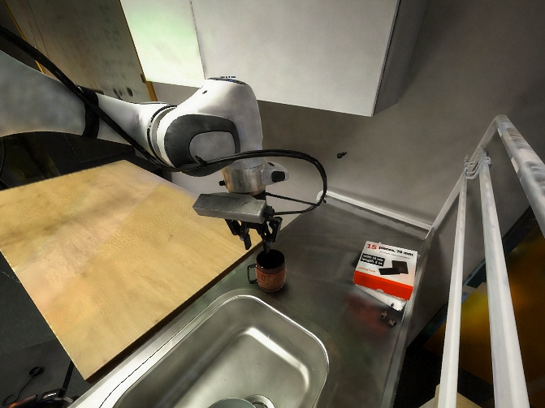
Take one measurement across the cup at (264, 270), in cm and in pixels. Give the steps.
Physical size ≈ 11.7 cm
Opposite edges: (246, 270), (286, 270)
Size in the image = 286 - 246 = 40 px
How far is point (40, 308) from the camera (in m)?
0.581
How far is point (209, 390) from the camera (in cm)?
58.5
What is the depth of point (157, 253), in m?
0.764
